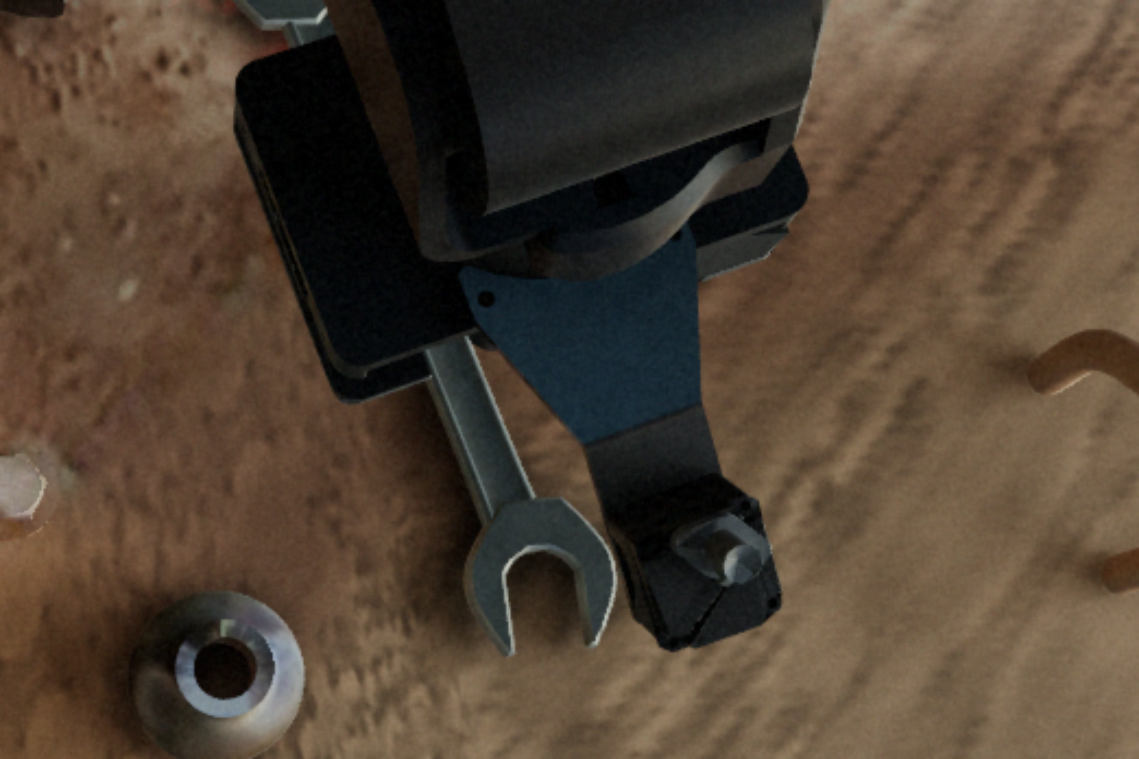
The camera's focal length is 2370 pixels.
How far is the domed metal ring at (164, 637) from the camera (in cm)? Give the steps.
Actual span ≈ 4.2 cm
Opposite edges: (126, 678), (303, 678)
Span in pixels = 303 − 126 = 177 px
Depth = focal length × actual span / span in pixels = 2370 × 4.2 / 177 = 56.2 cm
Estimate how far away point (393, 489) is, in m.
0.61
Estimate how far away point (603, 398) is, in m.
0.46
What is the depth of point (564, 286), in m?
0.47
